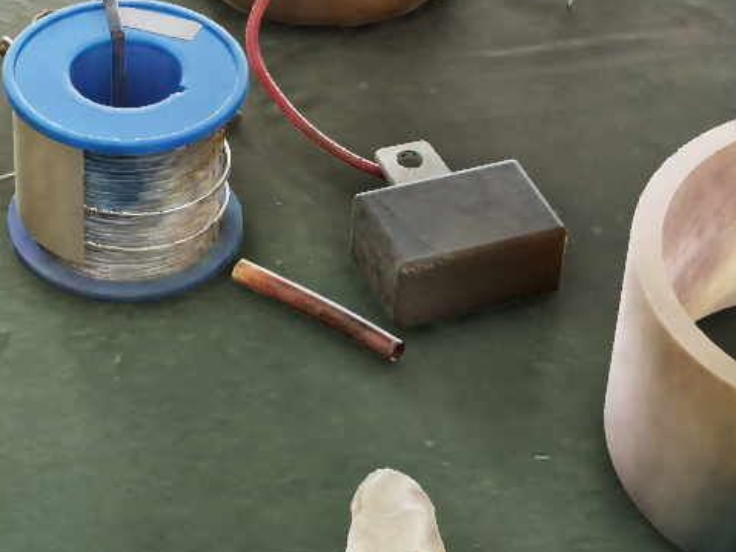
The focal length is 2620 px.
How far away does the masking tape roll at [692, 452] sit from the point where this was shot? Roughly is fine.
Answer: 0.46 m
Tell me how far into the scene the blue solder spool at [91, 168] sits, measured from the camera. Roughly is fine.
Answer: 0.51 m
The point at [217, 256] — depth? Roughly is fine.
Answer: 0.53 m
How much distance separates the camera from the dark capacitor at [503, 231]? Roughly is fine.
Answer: 0.52 m
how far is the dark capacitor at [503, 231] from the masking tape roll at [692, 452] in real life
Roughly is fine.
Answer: 0.08 m
